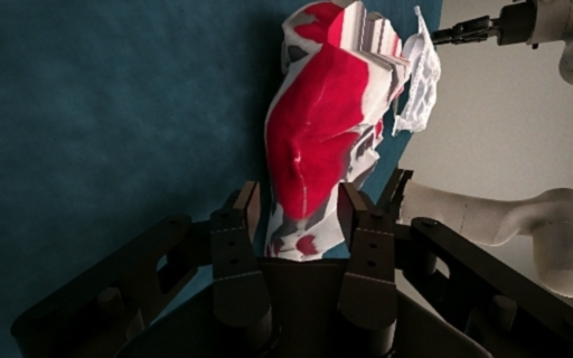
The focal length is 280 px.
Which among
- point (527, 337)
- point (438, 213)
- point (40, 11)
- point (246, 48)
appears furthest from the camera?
point (438, 213)

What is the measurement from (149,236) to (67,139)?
0.046 m

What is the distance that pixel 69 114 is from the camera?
98 mm

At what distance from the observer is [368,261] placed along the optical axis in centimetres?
7.6

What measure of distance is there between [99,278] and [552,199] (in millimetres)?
835

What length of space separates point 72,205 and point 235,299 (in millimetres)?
84

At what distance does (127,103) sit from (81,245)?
0.196 feet

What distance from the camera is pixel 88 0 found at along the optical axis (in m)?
0.097

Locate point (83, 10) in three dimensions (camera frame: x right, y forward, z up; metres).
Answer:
(-0.071, 0.096, 0.059)

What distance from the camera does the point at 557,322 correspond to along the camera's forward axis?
0.063 meters

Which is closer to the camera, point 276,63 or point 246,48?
point 246,48

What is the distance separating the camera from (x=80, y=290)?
73mm

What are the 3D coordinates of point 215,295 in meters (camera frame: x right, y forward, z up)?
(-0.016, 0.061, -0.026)

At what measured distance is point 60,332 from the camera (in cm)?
6.3

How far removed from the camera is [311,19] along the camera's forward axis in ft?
0.438

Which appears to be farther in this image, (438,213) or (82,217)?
(438,213)

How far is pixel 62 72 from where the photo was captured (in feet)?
0.310
